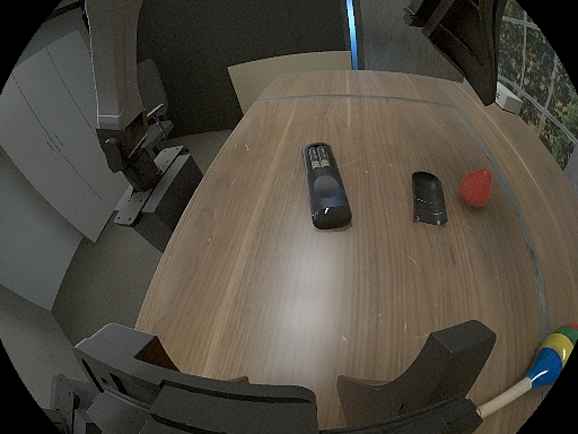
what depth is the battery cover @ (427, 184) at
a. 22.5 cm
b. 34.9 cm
a
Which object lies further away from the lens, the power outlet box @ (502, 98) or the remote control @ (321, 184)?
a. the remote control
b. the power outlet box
b
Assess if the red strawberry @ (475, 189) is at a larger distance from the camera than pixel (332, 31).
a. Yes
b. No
b
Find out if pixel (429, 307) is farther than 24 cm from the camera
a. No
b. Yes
a
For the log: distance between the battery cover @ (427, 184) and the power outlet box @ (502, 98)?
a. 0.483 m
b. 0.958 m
a
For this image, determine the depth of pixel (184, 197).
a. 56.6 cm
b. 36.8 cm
b
